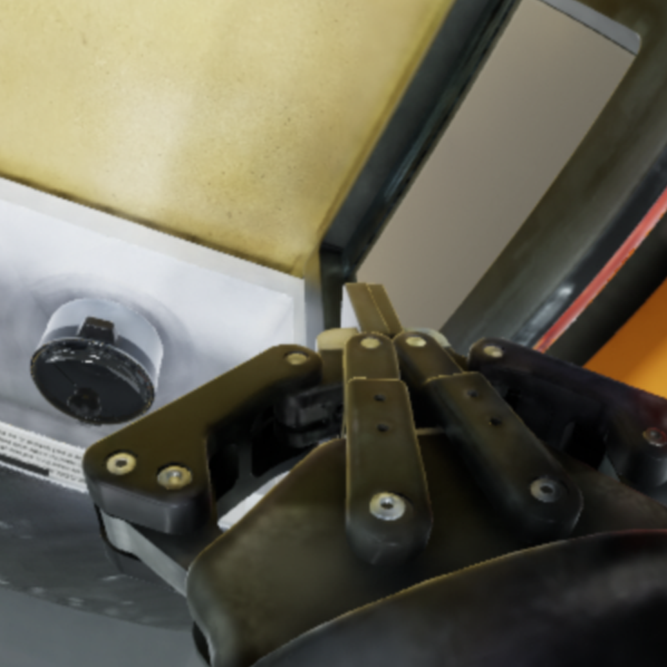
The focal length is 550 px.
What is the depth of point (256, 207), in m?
0.50
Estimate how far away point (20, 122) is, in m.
0.45
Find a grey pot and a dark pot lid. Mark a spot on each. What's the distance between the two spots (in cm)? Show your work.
Grey pot: at (102, 321), depth ≈ 45.6 cm
Dark pot lid: at (124, 386), depth ≈ 47.4 cm
Gap across the image ≈ 6.3 cm
Depth gap = 47.4 - 45.6 = 1.8 cm
Distance = sqrt(gap across the image^2 + depth gap^2) = sqrt(6.3^2 + 1.8^2) = 6.6 cm
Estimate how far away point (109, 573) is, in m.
0.38
